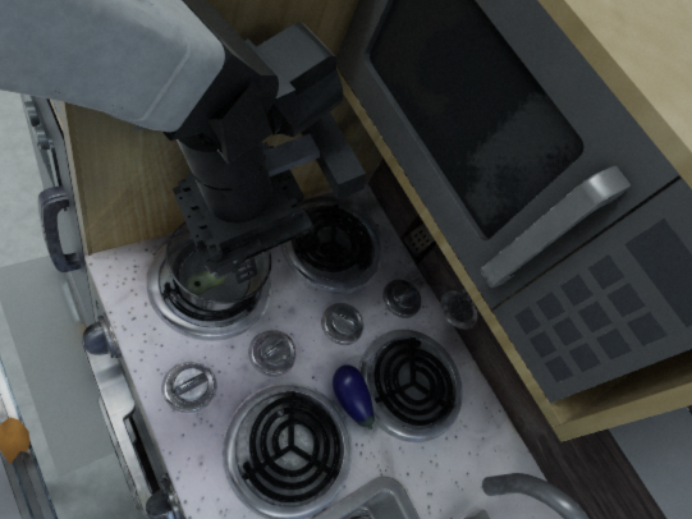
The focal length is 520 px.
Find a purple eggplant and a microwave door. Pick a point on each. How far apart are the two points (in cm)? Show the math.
Purple eggplant: at (356, 398), depth ≈ 55.0 cm
Microwave door: at (473, 136), depth ≈ 37.3 cm
Offset across the image ≈ 25.1 cm
Depth offset = 55.0 − 37.3 = 17.7 cm
Total distance = √(offset across the image² + depth offset²) = √(25.1² + 17.7²) = 30.7 cm
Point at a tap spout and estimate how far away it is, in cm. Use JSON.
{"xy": [500, 482], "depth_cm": 45.3}
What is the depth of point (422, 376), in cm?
62.3
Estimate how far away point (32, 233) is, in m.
1.137
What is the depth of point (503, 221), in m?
0.374
